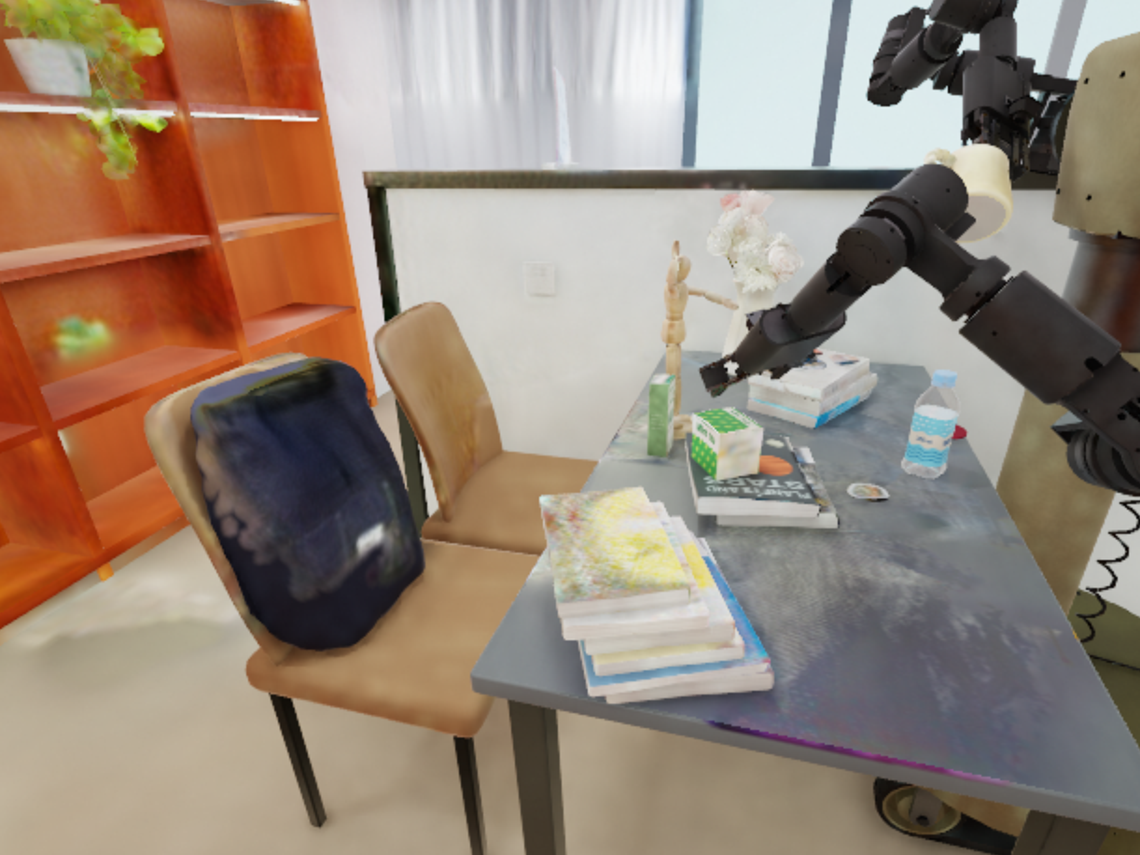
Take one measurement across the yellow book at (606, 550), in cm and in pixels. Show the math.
Actual size ~ 12.9 cm
Opposite edges: (548, 557), (671, 543)
Apparent size = sqrt((671 - 548)**2 + (557 - 543)**2) = 124 px
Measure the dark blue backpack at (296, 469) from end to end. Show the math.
Actual size ~ 49.5 cm
Opposite edges: (264, 371), (354, 643)
Apparent size = sqrt((354 - 264)**2 + (643 - 371)**2) = 287 px
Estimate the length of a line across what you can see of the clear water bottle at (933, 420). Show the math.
Actual size ~ 14.1 cm
Opposite edges: (920, 475), (942, 388)
Apparent size = sqrt((942 - 920)**2 + (475 - 388)**2) = 90 px
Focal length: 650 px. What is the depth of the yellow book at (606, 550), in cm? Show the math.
Distance from the camera = focal length * actual size / apparent size = 650 * 12.9 / 124 = 67.6 cm
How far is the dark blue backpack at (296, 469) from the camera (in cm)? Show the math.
Distance from the camera = focal length * actual size / apparent size = 650 * 49.5 / 287 = 112.1 cm
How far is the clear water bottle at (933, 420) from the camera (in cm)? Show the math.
Distance from the camera = focal length * actual size / apparent size = 650 * 14.1 / 90 = 101.8 cm
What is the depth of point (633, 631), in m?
0.601
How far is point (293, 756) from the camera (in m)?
1.219
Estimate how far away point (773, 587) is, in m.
0.784
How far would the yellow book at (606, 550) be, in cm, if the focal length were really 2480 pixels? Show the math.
Distance from the camera = focal length * actual size / apparent size = 2480 * 12.9 / 124 = 258.0 cm
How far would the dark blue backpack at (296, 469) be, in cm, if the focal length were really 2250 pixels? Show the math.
Distance from the camera = focal length * actual size / apparent size = 2250 * 49.5 / 287 = 388.1 cm
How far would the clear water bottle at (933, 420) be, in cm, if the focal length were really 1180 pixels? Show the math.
Distance from the camera = focal length * actual size / apparent size = 1180 * 14.1 / 90 = 184.9 cm
